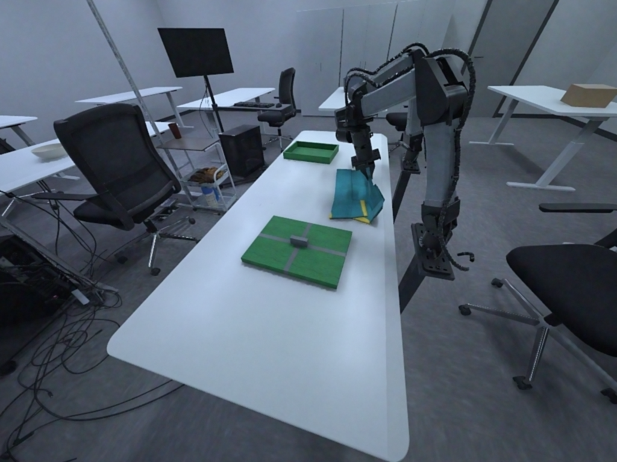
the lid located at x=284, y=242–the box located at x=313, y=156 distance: 66.1 centimeters
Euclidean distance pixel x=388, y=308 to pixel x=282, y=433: 85.9 centimeters
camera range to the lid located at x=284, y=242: 63.1 centimeters
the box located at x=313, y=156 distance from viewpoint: 109.6 centimeters
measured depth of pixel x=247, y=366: 40.3 centimeters
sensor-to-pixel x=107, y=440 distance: 86.9 centimeters
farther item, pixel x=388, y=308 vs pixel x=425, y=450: pixel x=425, y=450
